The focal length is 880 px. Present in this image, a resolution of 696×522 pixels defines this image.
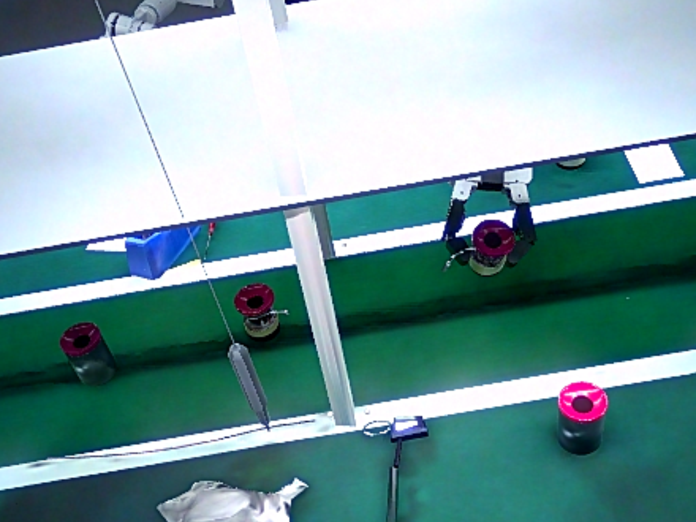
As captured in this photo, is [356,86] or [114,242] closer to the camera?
[356,86]

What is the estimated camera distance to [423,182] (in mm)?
1152

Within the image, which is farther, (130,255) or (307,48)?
(130,255)

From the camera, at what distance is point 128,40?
1.497 metres

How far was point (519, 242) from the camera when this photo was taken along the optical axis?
1632 millimetres

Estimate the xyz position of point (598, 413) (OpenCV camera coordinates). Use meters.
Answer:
(0.393, 0.239, 1.373)

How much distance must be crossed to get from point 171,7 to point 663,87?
1.814m

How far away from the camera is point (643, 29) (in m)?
1.316

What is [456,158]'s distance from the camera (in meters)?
1.167

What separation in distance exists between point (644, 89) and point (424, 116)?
0.985 feet

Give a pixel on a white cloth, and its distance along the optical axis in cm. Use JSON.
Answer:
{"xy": [206, 505], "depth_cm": 143.6}

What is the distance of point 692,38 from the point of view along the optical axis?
1.283 m

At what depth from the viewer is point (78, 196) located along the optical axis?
1220mm

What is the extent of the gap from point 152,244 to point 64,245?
667 mm

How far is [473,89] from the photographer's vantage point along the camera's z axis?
1.269m

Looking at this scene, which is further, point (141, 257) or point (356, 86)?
point (141, 257)

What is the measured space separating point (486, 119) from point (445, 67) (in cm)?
14.3

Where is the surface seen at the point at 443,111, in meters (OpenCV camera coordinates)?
(0.133, -0.208, 1.243)
